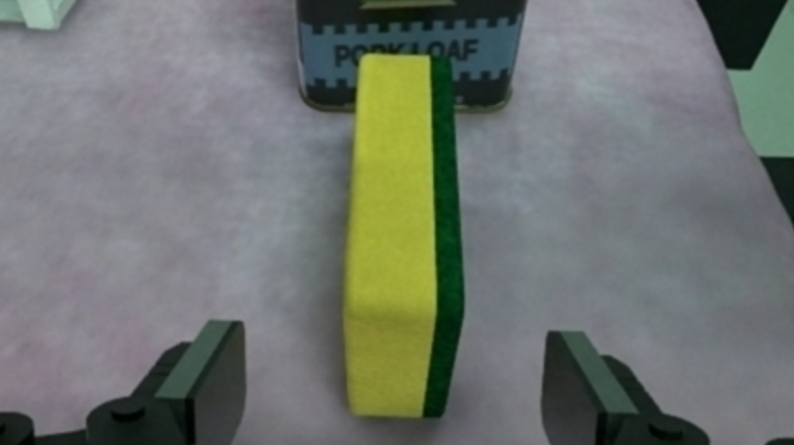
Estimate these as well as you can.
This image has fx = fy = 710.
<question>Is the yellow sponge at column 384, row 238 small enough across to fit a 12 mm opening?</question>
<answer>no</answer>
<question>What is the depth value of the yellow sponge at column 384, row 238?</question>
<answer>177 mm</answer>
